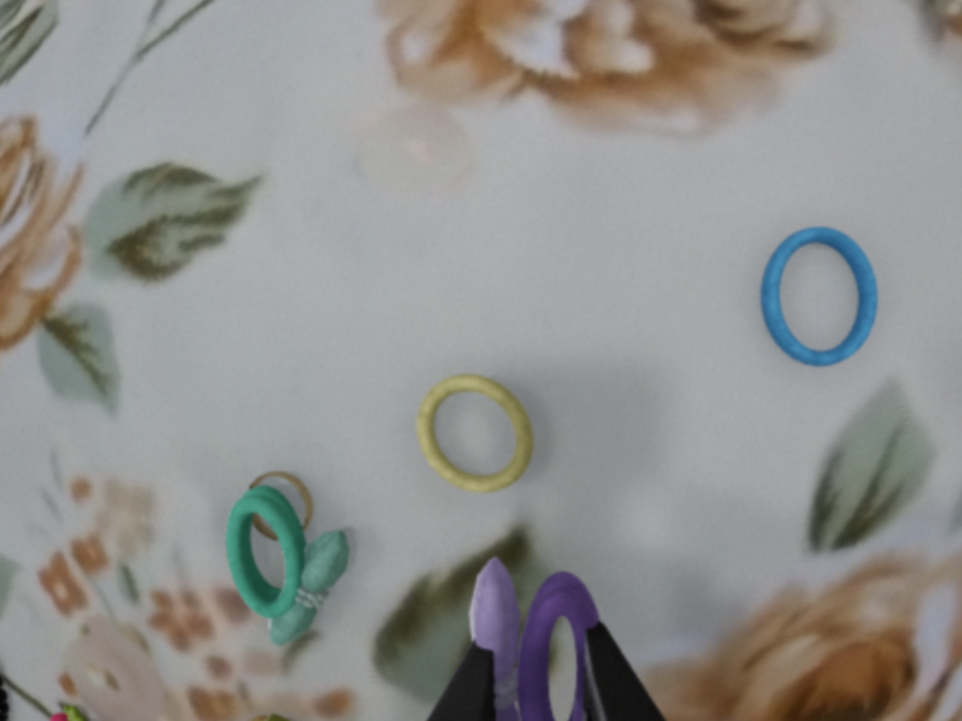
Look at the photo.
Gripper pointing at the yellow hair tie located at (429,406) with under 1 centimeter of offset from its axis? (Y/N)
N
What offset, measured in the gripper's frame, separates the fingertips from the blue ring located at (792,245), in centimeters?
7.2 centimeters right; 5.5 centimeters up; 8.3 centimeters forward
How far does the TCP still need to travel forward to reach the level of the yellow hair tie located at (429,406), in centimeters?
roughly 6.5 centimeters
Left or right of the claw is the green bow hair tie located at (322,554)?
left
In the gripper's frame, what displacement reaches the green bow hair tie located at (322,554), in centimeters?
5.8 centimeters left; 2.0 centimeters down; 4.4 centimeters forward
